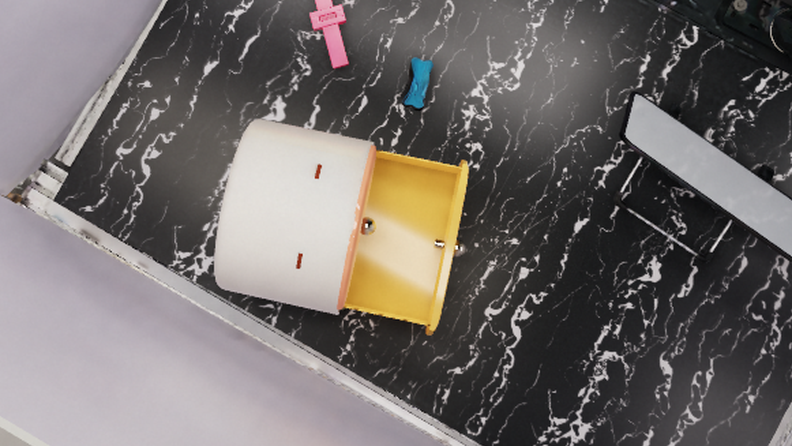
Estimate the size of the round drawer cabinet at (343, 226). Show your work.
Actual size ≈ 33.7 cm
Endpoints: (222, 202), (464, 251)
Size in the image = √((464 - 222)² + (251 - 202)²) = 247 px
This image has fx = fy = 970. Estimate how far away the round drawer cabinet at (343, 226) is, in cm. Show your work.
Distance = focal length × actual size / size in the image = 970 × 33.7 / 247 = 132.3 cm
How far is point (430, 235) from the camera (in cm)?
136.1
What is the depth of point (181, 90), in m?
1.518
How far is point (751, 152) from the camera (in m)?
1.441
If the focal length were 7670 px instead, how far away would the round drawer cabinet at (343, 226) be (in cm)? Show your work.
Distance = focal length × actual size / size in the image = 7670 × 33.7 / 247 = 1046.5 cm
